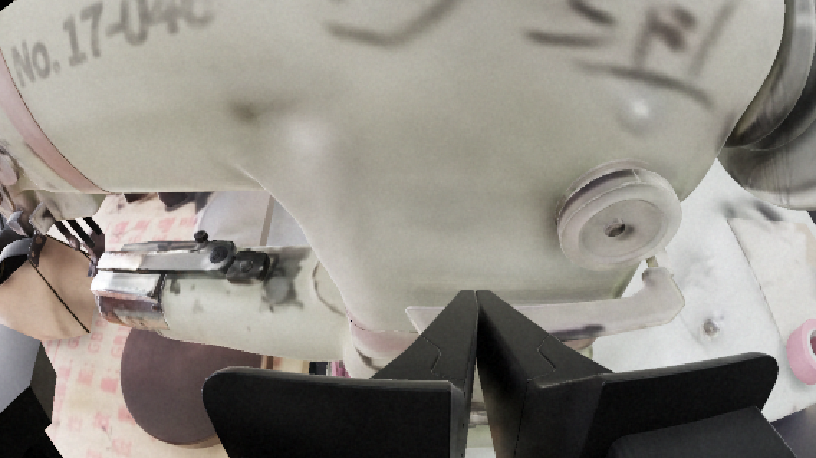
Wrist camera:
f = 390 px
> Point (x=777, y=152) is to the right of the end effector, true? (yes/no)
Yes.
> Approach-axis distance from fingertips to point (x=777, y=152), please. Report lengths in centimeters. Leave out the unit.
1.8
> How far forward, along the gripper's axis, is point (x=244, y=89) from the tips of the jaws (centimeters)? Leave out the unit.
0.6
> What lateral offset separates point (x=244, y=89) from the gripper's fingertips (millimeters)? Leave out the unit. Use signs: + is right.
-65
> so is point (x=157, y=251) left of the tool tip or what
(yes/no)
Yes.
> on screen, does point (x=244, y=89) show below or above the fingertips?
Above.
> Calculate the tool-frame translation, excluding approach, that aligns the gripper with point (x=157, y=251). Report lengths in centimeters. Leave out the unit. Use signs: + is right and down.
[-23.5, 3.8]
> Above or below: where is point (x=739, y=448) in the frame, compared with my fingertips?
Below.
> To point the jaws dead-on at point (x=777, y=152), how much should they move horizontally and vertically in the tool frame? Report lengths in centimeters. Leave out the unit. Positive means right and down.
[12.2, -4.9]
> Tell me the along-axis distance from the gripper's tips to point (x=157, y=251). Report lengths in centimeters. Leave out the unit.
13.0
